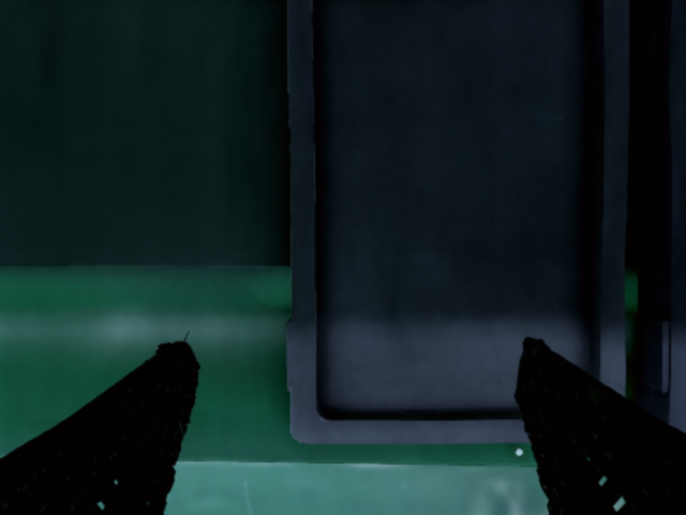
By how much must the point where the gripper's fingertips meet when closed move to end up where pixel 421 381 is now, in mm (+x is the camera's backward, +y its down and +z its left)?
(-84, 35, -37)

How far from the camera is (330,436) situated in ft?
0.588

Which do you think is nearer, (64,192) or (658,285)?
(658,285)

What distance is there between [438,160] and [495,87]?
4.6 cm

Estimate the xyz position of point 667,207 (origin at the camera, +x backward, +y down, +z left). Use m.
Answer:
(-0.176, -0.024, -0.155)

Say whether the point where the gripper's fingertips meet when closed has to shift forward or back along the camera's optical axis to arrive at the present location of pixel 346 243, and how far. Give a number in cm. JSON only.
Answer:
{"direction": "forward", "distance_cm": 8.3}

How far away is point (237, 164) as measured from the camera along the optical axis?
0.200m

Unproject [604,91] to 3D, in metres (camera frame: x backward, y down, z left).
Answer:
(-0.173, -0.078, -0.123)

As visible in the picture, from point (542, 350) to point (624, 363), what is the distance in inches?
4.81

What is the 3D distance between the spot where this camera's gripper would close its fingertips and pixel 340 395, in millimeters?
95

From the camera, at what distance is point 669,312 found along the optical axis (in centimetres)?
17.5

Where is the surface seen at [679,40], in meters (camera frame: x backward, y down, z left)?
(-0.171, -0.101, -0.156)

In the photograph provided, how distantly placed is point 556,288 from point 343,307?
0.108 metres

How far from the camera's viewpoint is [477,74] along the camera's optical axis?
18.4 cm

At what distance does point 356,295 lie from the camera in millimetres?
188

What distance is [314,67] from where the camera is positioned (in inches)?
7.31

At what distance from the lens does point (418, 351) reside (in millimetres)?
188

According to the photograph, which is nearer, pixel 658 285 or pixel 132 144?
pixel 658 285

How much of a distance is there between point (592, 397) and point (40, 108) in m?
0.274

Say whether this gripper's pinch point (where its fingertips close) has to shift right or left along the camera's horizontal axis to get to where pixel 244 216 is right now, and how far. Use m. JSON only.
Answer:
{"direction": "left", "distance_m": 0.057}

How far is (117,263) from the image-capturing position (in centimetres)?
20.3

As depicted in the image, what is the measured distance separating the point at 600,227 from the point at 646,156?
50 millimetres

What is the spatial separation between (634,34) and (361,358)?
0.221 meters

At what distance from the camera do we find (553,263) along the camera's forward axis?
0.185m
